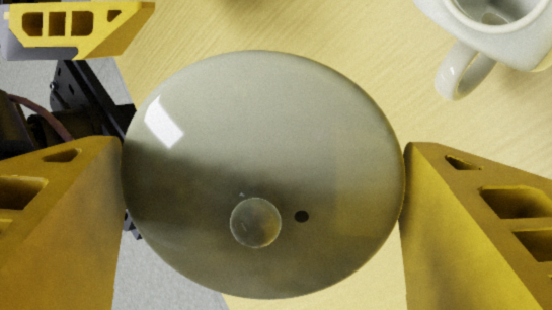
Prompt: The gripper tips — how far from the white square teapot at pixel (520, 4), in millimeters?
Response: ~180 mm

